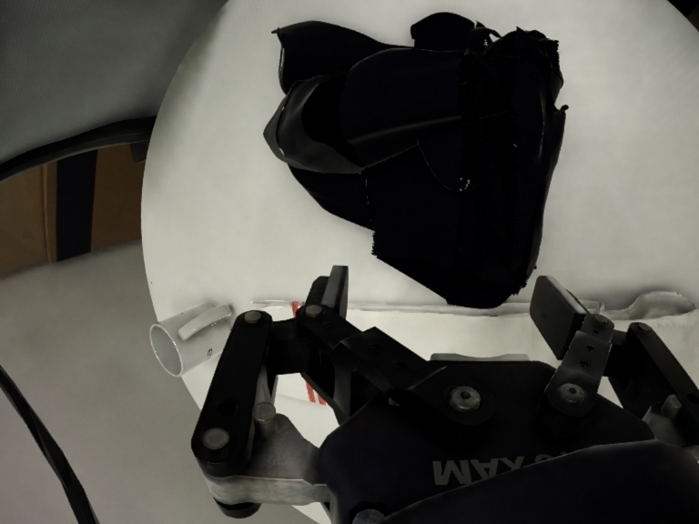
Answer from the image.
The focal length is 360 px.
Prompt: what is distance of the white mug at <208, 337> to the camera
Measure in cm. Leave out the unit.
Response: 47

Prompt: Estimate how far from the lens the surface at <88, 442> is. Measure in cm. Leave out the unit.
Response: 67

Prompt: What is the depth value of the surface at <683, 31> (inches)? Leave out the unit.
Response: 6

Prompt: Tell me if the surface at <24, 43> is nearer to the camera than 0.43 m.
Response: Yes.

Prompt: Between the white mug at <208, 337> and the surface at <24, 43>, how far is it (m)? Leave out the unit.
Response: 0.43

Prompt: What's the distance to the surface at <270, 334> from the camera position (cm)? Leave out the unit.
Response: 10

